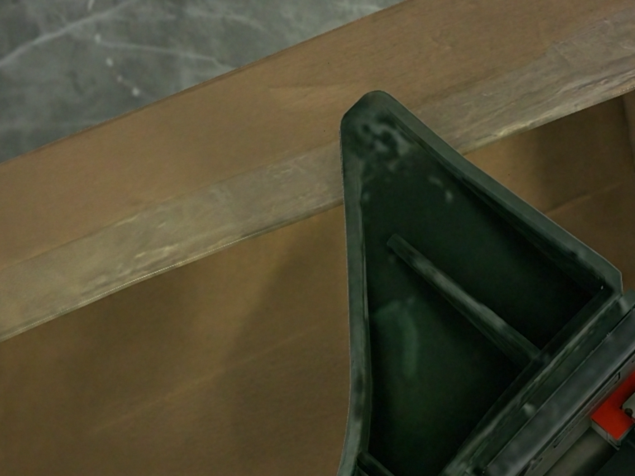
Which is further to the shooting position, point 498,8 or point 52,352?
point 52,352

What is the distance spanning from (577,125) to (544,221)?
153 mm

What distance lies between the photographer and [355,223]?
1.749 feet

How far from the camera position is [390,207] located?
0.54m

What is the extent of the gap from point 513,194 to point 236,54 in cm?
31.3

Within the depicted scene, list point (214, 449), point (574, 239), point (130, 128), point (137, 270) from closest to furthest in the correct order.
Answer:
point (574, 239)
point (137, 270)
point (130, 128)
point (214, 449)

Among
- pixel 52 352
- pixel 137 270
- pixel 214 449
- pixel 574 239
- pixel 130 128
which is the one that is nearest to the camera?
pixel 574 239

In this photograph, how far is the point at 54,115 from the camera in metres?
0.82

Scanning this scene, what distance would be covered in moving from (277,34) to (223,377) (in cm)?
16.9

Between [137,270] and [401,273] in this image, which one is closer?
[401,273]

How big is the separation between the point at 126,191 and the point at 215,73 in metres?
0.24

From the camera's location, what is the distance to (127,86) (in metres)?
0.83

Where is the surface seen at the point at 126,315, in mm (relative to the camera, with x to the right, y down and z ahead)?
(-51, 21, 665)

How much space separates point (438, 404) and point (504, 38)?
11.4cm

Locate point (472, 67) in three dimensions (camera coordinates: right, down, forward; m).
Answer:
(0.037, -0.040, 0.592)

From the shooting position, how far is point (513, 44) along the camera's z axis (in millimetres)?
594

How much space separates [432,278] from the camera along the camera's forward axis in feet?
1.72

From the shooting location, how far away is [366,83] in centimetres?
59.8

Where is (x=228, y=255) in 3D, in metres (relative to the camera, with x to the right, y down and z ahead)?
(-0.024, 0.005, 0.661)

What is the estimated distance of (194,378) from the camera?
0.69 meters

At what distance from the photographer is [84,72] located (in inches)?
32.54

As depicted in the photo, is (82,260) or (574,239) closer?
(574,239)

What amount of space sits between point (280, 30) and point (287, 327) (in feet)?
0.55
